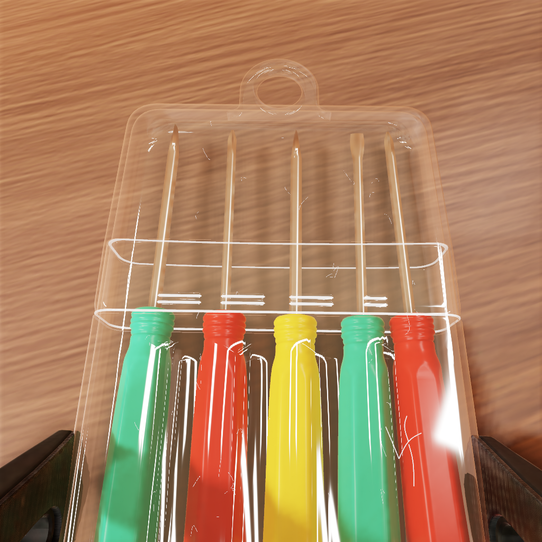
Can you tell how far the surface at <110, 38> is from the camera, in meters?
0.143 m
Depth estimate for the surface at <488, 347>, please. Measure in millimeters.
109 mm
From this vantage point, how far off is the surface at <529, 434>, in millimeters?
102 mm
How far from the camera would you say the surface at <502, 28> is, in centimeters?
14.4 cm
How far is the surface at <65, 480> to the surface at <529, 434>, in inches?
3.7 in
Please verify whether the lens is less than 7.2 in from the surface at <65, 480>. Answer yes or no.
yes
